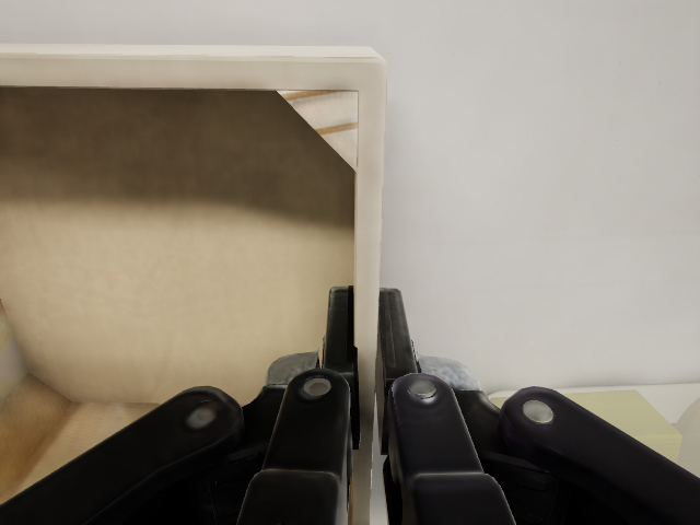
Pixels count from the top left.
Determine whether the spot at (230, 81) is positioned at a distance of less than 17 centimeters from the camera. Yes.
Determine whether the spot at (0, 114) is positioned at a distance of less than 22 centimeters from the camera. Yes.
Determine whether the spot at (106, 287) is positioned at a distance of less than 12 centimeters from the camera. No.
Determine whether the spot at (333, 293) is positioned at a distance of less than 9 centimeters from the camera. No.
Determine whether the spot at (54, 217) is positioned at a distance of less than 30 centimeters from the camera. Yes.
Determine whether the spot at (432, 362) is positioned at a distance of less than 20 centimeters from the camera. Yes.
